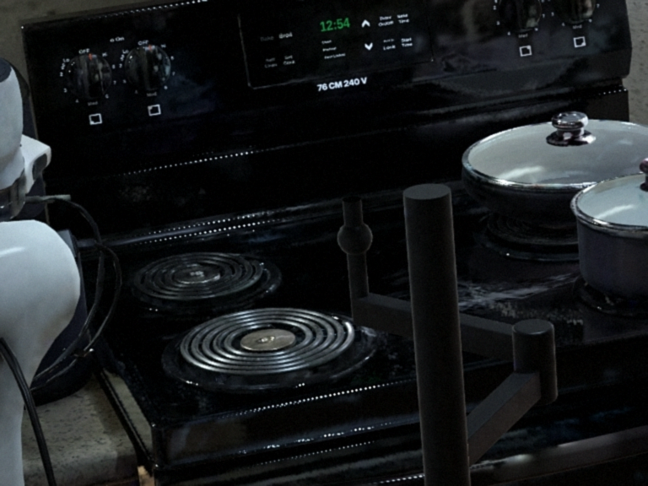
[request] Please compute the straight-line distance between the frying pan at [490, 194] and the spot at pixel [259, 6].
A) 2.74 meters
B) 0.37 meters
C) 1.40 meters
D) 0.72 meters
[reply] B) 0.37 meters
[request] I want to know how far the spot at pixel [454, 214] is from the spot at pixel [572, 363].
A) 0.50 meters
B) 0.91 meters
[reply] A) 0.50 meters
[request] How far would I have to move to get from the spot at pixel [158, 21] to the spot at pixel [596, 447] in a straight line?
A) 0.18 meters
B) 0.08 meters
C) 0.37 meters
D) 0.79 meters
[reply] D) 0.79 meters
